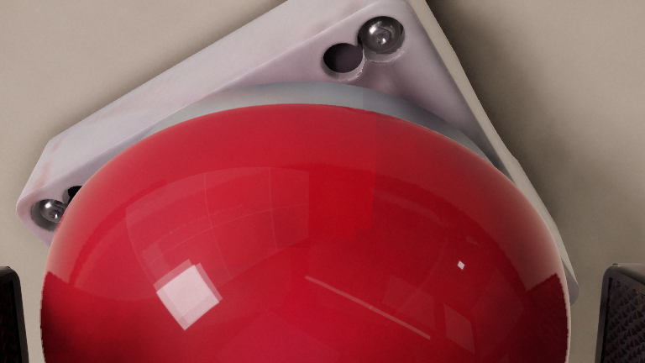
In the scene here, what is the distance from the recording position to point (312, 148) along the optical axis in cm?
10.4

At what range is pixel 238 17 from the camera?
144 millimetres

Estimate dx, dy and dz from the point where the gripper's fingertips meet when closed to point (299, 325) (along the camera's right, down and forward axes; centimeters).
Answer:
(-0.1, -0.7, -3.7)

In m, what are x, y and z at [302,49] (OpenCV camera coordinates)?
(-0.003, -0.021, 0.123)

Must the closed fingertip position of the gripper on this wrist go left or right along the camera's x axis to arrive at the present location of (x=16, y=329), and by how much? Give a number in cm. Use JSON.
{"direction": "left", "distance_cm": 5.0}

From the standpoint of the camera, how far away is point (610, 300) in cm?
12.8

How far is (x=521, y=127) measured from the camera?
159 millimetres

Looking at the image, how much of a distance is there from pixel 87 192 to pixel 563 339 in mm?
76

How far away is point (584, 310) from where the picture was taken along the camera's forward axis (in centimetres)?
19.1

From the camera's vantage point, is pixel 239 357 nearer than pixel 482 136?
Yes

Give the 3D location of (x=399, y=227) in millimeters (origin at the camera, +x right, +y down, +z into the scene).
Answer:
(10, 6, 100)

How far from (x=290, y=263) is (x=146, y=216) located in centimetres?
2.1

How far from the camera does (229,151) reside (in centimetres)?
10.4

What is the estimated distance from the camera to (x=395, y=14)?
0.394 ft

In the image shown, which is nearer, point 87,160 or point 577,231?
point 87,160

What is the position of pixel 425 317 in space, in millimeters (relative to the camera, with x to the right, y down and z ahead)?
(13, 18, 99)

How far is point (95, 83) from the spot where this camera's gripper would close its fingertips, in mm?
65

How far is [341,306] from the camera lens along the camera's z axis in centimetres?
9.7

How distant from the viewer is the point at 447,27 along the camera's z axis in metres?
0.146

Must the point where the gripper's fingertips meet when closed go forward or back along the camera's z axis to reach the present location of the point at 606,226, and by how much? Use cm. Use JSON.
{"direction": "forward", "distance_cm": 4.1}

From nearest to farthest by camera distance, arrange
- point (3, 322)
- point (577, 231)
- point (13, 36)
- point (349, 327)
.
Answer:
point (349, 327) → point (3, 322) → point (13, 36) → point (577, 231)

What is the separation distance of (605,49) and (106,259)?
102 millimetres

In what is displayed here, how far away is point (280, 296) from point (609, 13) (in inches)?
3.48

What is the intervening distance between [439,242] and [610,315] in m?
0.044

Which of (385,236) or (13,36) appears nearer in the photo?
(385,236)

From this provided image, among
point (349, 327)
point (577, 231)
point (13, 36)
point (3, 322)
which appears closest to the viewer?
point (349, 327)
